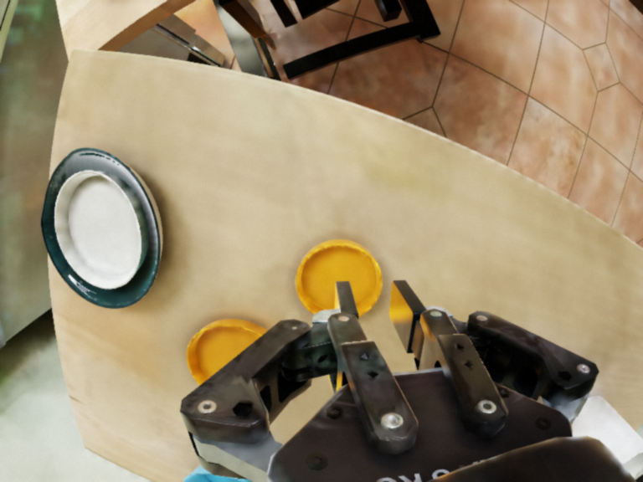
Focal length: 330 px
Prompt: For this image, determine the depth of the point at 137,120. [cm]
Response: 20.0

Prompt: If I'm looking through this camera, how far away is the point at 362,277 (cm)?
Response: 22.8

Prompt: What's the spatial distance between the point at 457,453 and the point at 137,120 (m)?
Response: 0.257

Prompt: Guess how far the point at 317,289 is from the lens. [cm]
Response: 23.1

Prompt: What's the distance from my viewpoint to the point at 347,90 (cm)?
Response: 99.2

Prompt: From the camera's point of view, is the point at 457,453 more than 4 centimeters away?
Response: yes

